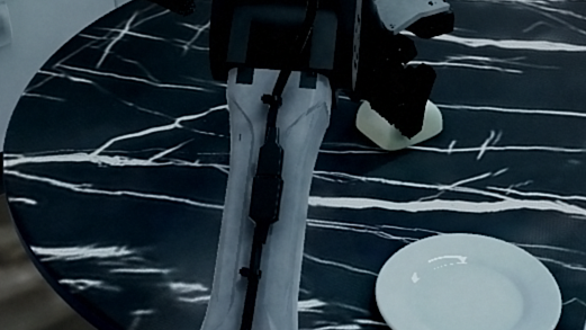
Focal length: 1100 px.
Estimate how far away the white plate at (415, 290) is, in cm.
91.6
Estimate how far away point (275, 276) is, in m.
0.64
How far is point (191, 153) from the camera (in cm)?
107.5
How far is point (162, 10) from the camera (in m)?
1.30
